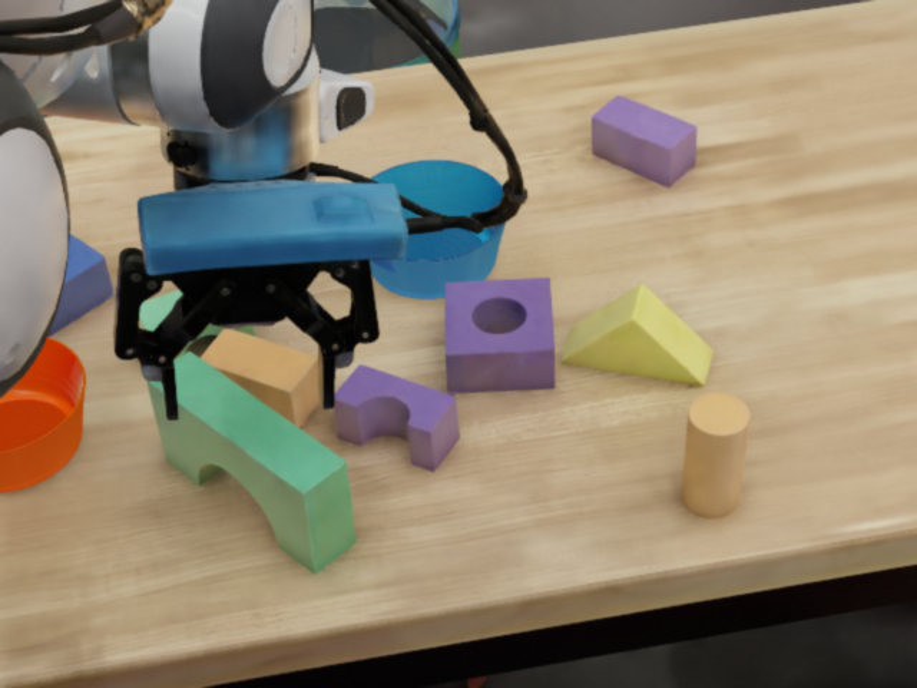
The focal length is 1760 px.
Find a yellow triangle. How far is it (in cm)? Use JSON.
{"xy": [666, 353], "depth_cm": 120.5}
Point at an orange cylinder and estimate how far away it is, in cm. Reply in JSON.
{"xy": [721, 429], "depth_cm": 108.0}
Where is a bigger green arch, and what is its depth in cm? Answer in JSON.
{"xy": [268, 456], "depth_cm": 108.2}
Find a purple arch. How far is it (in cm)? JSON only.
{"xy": [421, 424], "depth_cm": 114.9}
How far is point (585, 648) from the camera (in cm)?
118.0
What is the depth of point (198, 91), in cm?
81.2
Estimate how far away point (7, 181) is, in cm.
44.8
